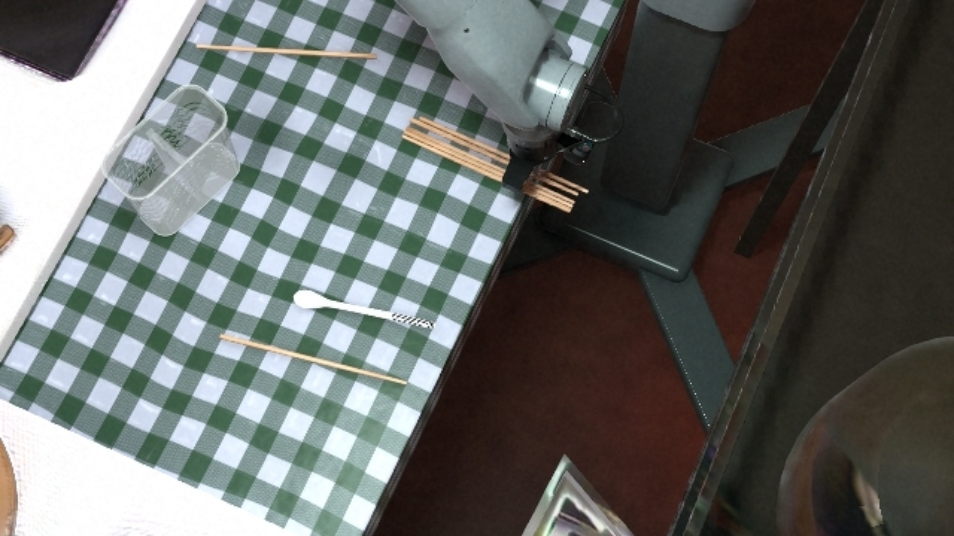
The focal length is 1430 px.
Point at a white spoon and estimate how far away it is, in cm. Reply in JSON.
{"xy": [307, 301], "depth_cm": 179.6}
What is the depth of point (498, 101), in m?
1.55
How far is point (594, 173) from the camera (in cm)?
248.2
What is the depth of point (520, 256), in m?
2.46
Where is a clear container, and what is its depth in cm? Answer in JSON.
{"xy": [187, 197], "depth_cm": 177.6}
